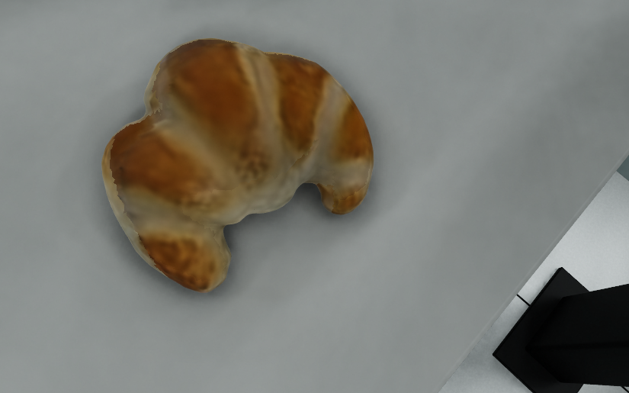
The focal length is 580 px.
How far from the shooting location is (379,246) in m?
0.240

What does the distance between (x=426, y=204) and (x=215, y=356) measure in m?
0.106

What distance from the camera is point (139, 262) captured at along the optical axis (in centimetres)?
22.7

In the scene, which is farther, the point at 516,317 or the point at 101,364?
the point at 516,317

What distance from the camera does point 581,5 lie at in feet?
0.938

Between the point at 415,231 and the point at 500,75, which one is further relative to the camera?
the point at 500,75

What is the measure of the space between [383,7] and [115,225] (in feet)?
0.514

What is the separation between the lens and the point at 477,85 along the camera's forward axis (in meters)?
0.266

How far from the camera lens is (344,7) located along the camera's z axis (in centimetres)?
27.0

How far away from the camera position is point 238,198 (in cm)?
20.5

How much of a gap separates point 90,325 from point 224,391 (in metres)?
0.056

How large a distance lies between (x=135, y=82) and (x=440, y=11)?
146 millimetres

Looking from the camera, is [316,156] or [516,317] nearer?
[316,156]

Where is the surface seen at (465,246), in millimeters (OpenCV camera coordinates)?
(64, 21, 244)

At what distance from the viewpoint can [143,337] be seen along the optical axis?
0.220m

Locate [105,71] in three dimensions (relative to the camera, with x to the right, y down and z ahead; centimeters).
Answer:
(-9.0, -5.4, 24.7)

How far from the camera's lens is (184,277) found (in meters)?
0.215
